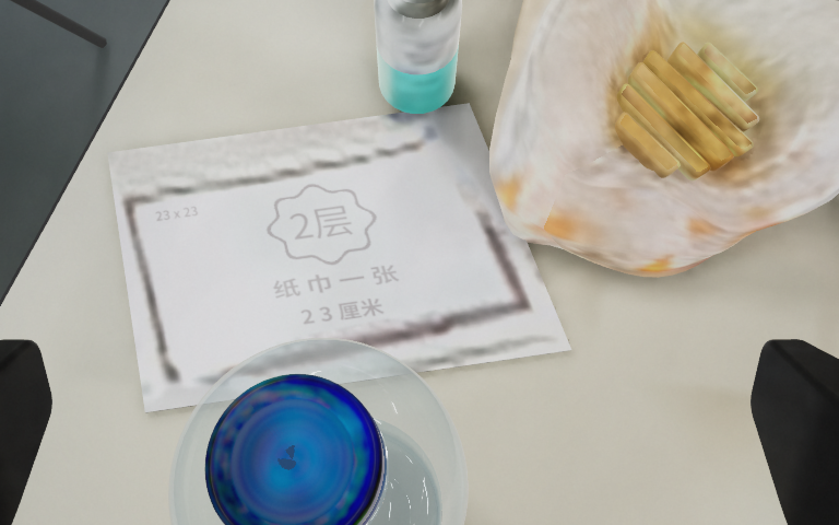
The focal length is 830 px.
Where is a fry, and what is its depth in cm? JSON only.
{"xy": [702, 73], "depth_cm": 35.9}
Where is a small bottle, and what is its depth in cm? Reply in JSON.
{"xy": [403, 51], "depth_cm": 34.7}
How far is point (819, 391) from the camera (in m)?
0.09
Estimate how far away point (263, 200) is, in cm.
37.7
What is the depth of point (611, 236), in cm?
35.2
